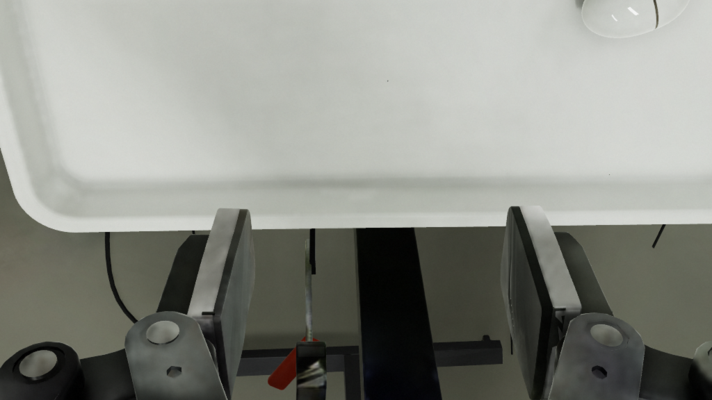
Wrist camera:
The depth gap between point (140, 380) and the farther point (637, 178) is 37.7 cm.
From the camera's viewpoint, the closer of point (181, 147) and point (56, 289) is point (181, 147).
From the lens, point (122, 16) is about 40.6 cm away.
